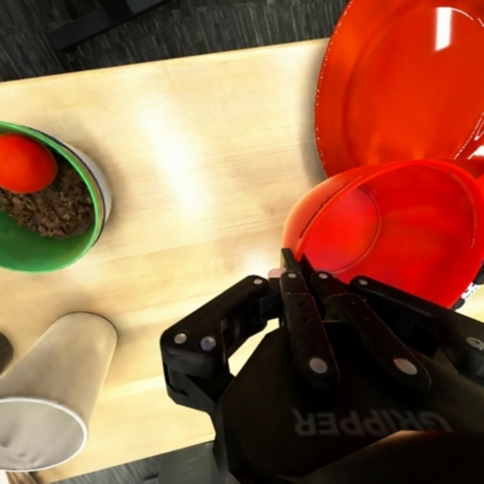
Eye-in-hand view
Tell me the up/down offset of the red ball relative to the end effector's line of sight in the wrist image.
5.7cm up
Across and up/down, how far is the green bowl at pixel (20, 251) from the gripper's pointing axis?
24.0cm to the left and 1.4cm down
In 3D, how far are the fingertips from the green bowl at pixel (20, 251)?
24.4cm
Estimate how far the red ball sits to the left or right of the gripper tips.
20.0cm to the left
